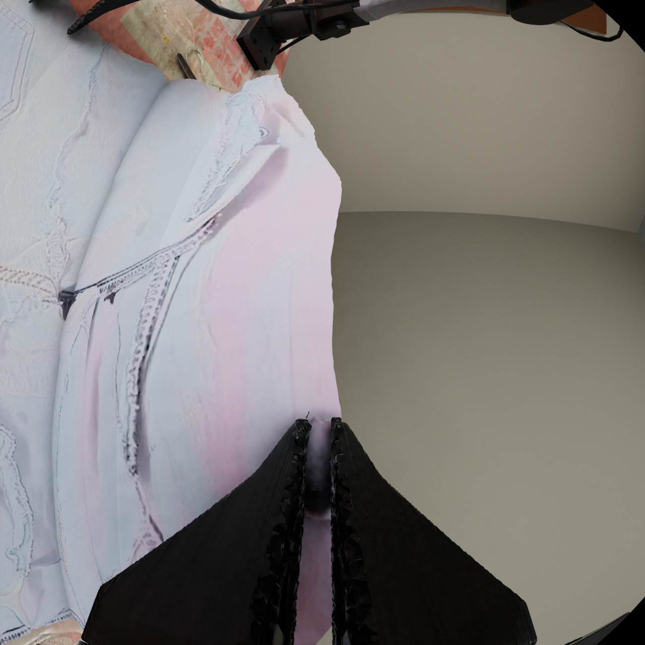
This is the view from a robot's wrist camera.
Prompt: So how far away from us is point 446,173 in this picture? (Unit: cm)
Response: 168

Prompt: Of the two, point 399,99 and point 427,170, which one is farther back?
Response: point 427,170

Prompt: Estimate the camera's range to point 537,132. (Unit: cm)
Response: 128

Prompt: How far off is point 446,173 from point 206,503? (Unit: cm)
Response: 200

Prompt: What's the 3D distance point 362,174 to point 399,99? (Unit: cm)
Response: 54

